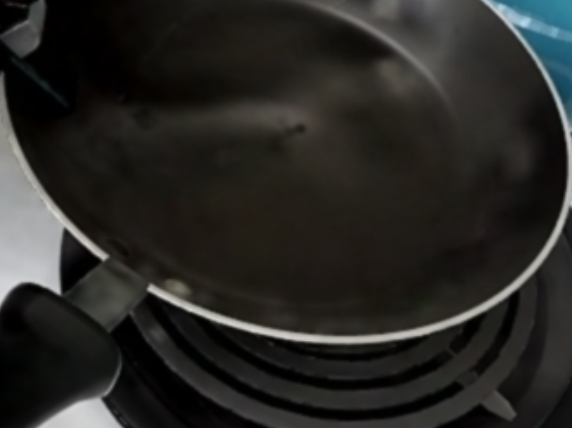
Would the black frying pan at (415,129) be more than 20 inches from the camera in this shot?
Answer: No
Tell me the depth offset from the surface at (460,293) to the surface at (383,149). No need to be exact.
Answer: 2 inches
Which is nearer to the camera, would you say: the surface at (314,71) or the surface at (513,302)?
Answer: The surface at (314,71)
The surface at (205,125) or the surface at (276,304), farther from camera?
Answer: The surface at (205,125)
depth from camera for the surface at (545,160)
No need to be exact.
Answer: 11 inches
Based on this photo, what's the distance between the surface at (460,293) and the surface at (383,149)? No need to be exact.
Answer: 3 inches
How far from the black frying pan at (415,129) is the surface at (314,71)? No need to be exact.
Answer: 2 inches
